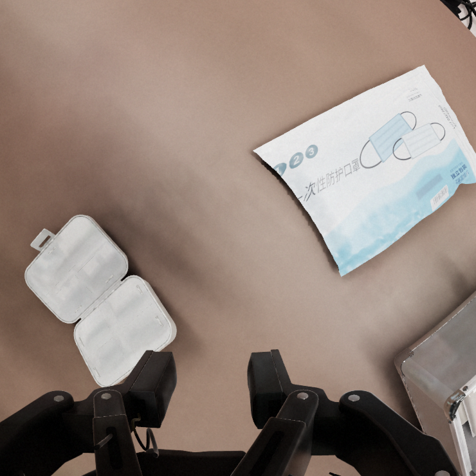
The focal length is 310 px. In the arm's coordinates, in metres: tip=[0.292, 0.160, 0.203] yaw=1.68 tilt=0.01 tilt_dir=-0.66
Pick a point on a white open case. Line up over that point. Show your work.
White open case: at (118, 314)
Going straight down, the gripper lands at: (223, 303)
Gap right in the image ≈ -0.103 m
Gap up in the image ≈ -0.004 m
Image right, in the arm's axes = (cos(yaw), sin(yaw)) = (cos(1.68), sin(1.68)) = (-0.109, 0.994)
Image up, in the arm's axes = (-sin(yaw), cos(yaw)) = (-0.994, -0.109)
Move = gap right * image right + gap up * image up = -0.103 * (-0.109, 0.994) + (-0.004) * (-0.994, -0.109) = (0.015, -0.102) m
Goal = tip + move = (0.292, 0.160) + (0.015, -0.102) = (0.307, 0.058) m
Distance to move = sqrt(0.015^2 + (-0.102)^2) = 0.103 m
Already lined up (within 0.02 m)? 0.103 >= 0.02, so no
